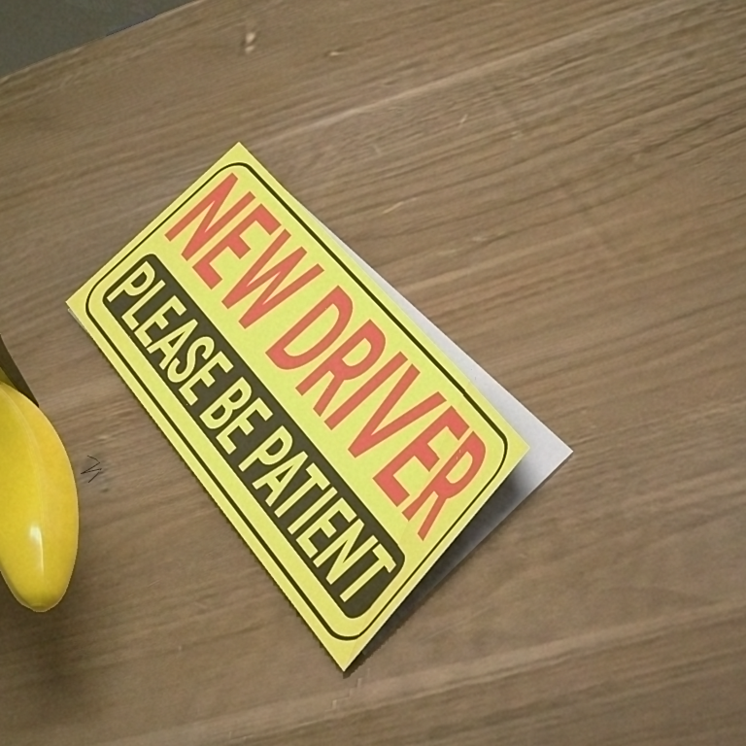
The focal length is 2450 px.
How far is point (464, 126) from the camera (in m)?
0.970
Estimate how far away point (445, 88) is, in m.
0.990
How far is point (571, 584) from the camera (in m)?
0.810
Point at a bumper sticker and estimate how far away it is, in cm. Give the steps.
Position in the image: (283, 311)
Edge pixels: (204, 486), (399, 307)
Size in the image = √((399 - 204)² + (486 - 307)²) = 265 px
Real size ≈ 10.0 cm
Distance from the camera = focal length × real size / size in the image = 2450 × 10.0 / 265 = 92.5 cm
